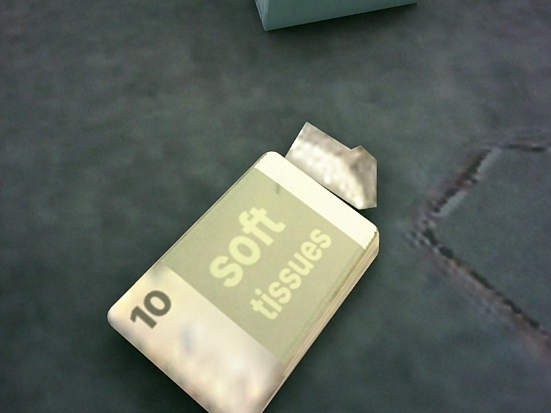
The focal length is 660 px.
camera-to-point at (316, 277) distance (centimetres):
20.8
the point at (299, 292) camera depth (centimetres):
20.5
point-to-point distance the point at (316, 277)–the point at (189, 248) (centimetres):
4.1
